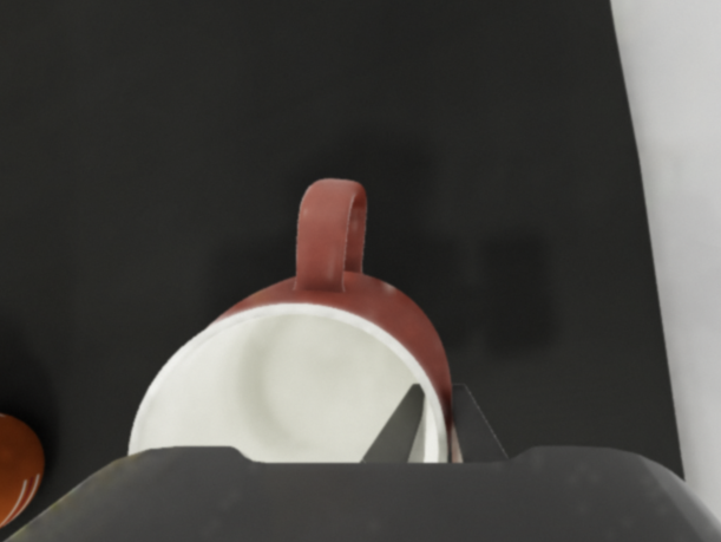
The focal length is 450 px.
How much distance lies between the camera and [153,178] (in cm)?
28.2

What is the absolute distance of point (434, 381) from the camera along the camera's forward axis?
0.411ft

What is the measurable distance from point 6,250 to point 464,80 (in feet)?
0.892

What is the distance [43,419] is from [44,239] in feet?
0.308

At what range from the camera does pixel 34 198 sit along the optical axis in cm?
28.5

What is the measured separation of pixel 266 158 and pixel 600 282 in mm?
216

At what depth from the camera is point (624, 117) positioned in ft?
0.878

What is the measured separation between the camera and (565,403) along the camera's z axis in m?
0.251

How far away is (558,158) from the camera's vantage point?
268 mm

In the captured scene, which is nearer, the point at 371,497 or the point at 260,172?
the point at 371,497

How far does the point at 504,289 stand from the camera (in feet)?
0.857

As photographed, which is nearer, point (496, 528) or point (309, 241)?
point (496, 528)

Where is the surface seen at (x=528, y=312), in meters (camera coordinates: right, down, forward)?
(0.104, 0.025, 0.259)

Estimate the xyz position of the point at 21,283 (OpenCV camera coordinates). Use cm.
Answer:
(-17.0, 0.6, 28.0)

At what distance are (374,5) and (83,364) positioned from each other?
0.870 ft

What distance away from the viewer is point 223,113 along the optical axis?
0.284 metres

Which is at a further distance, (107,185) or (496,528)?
(107,185)

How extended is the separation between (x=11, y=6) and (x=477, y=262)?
303 mm

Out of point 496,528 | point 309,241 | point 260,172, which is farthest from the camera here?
point 260,172

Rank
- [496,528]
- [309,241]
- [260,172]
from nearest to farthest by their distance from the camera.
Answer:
[496,528]
[309,241]
[260,172]

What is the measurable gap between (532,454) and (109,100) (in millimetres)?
319

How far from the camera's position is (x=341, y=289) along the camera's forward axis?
138mm

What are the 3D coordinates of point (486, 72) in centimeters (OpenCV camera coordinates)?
(8.4, -12.8, 27.7)
